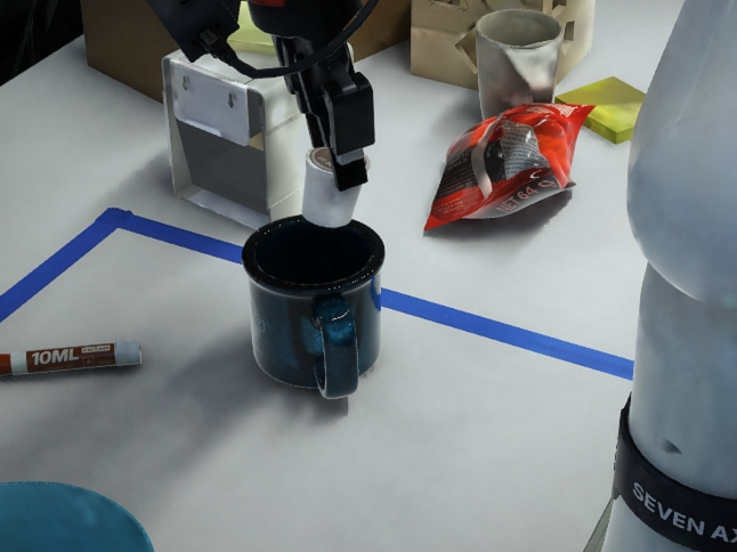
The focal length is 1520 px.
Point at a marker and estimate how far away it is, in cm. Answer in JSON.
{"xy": [56, 359], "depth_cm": 111.6}
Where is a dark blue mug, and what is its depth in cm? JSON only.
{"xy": [321, 279], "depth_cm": 116.5}
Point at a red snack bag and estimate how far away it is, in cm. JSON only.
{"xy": [484, 168], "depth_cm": 127.7}
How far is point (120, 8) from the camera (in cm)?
147.2
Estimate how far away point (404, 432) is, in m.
1.073
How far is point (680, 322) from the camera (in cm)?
72.3
